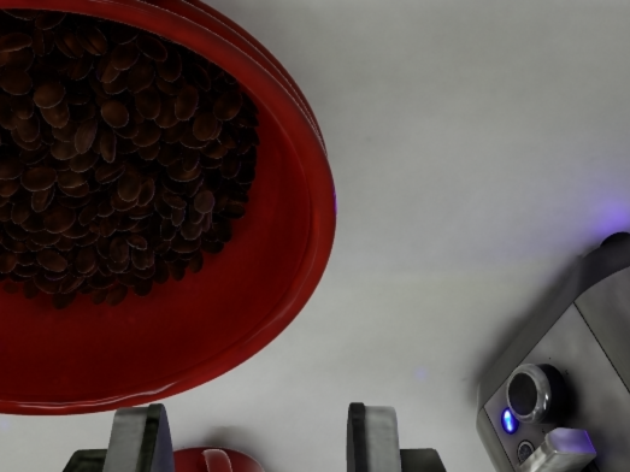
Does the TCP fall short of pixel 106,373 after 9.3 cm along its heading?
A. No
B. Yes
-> B.
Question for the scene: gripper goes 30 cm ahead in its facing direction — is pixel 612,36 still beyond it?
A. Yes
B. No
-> B.
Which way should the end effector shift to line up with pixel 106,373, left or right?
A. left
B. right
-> A.
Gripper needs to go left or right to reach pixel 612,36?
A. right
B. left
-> A.
